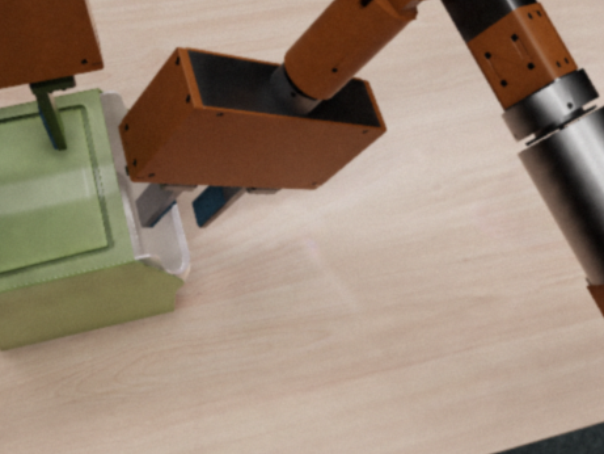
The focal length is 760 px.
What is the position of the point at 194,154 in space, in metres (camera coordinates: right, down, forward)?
(-0.068, -0.046, 0.482)

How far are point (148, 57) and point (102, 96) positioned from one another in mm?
169

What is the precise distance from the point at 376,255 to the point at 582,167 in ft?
0.940

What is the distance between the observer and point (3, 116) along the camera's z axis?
54.8 centimetres

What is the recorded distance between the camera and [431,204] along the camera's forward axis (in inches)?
27.08

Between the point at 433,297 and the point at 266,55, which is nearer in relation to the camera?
the point at 433,297

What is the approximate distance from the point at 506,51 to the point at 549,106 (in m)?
0.040

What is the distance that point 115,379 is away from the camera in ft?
1.992

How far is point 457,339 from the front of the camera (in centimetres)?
64.1

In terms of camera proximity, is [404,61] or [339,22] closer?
[339,22]

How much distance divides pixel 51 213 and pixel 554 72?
1.105ft

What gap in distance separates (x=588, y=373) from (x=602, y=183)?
0.296 m

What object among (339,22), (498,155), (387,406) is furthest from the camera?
(498,155)

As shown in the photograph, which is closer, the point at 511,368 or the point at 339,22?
the point at 339,22

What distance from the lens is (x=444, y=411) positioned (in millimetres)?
616

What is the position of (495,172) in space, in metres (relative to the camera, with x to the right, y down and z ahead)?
(0.181, -0.051, 0.705)

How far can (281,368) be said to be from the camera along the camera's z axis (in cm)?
62.0

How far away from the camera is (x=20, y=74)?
441 mm

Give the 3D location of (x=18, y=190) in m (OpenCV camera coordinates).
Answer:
(-0.194, -0.025, 0.527)

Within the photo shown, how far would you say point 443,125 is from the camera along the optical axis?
0.721 metres

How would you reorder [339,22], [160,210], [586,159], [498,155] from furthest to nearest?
[498,155] > [160,210] > [339,22] > [586,159]

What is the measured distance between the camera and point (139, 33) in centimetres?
73.5

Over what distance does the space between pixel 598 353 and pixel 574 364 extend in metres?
0.024
